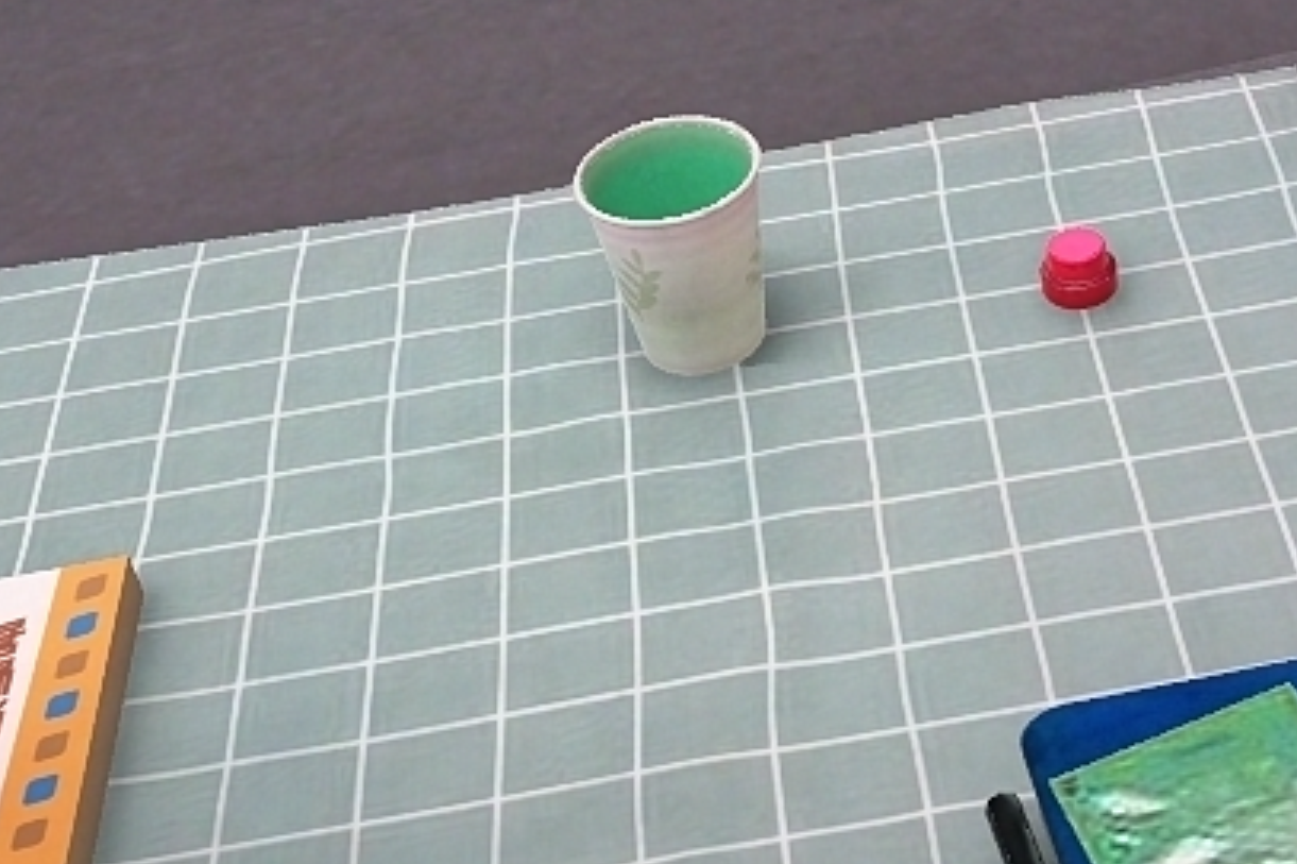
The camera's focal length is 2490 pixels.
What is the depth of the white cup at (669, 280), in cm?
100.0
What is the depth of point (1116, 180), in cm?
107.9
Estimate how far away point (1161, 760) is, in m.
0.753
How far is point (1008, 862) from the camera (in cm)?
75.0
